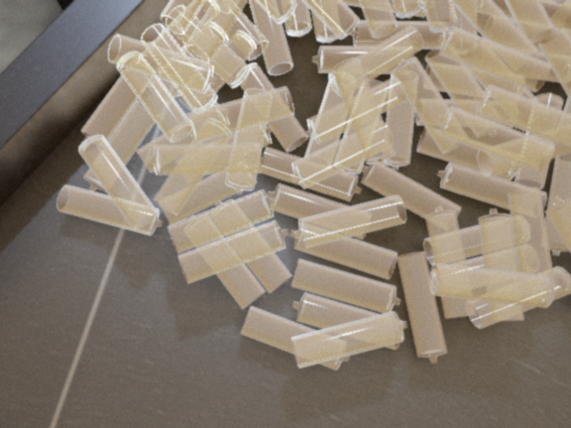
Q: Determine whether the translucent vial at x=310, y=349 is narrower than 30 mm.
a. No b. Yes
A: b. Yes
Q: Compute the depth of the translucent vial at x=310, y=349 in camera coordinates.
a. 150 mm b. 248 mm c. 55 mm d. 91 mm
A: b. 248 mm
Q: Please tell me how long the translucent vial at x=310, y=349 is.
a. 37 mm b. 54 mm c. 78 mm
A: b. 54 mm
